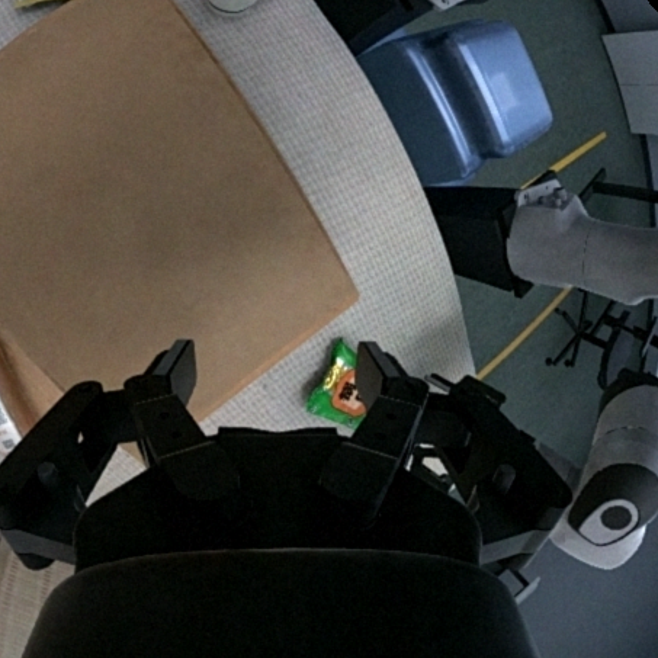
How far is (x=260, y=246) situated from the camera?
0.255 metres

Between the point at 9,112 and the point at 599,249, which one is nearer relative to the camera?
the point at 9,112

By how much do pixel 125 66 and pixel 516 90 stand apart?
54.8 cm

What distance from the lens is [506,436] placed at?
0.085m

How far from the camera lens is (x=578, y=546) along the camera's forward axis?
0.832 feet

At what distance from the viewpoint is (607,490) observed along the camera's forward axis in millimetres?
211

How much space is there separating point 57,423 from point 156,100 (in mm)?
223

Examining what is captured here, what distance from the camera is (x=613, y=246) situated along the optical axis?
0.360m

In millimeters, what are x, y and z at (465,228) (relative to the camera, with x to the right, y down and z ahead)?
(251, -180, 584)

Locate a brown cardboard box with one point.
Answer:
[157, 191]

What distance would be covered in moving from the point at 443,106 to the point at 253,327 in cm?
46.6

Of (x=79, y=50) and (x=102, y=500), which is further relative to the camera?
(x=79, y=50)

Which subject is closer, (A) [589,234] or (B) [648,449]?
(B) [648,449]

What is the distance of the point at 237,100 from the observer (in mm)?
210

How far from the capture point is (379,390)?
0.120 m

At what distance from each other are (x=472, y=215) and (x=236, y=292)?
1.562ft

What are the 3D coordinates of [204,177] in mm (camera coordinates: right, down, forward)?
(-85, -109, 220)

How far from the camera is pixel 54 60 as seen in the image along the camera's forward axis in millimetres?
136
